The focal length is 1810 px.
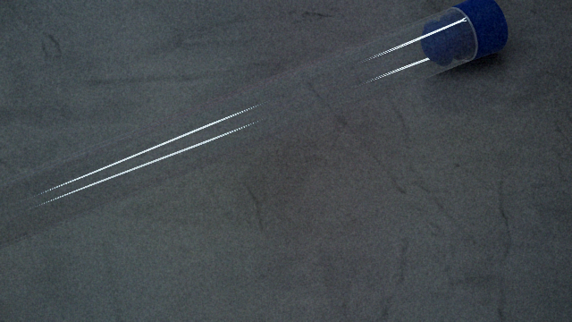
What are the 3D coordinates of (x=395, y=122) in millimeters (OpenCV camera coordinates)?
(28, -10, 463)

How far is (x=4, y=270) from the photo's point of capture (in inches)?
16.59

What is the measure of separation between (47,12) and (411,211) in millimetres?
143

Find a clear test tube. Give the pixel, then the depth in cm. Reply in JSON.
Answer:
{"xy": [86, 186], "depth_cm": 42.8}

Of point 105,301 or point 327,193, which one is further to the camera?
point 327,193

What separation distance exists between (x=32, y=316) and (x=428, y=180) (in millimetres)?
103

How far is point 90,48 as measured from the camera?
0.502m

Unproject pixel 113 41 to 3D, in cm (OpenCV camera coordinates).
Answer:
(-4.8, -3.3, 50.5)

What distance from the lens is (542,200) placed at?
43.2 cm

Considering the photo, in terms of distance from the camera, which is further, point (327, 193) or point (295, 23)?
point (295, 23)

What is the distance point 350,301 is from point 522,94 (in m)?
0.095

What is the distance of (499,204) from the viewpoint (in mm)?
432

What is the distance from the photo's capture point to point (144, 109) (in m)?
0.475

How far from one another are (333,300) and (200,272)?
0.033m

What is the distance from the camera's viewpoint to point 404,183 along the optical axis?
1.447 ft

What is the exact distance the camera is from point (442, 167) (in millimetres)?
446

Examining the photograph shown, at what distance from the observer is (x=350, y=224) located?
1.406 feet
